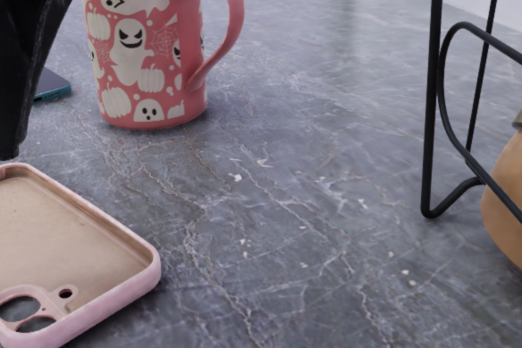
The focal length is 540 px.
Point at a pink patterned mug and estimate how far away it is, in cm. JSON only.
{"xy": [158, 10], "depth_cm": 36.5}
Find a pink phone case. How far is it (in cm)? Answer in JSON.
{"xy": [35, 224], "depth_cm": 29.3}
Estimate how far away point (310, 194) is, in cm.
31.1
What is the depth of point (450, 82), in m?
0.46
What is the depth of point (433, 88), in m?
0.25
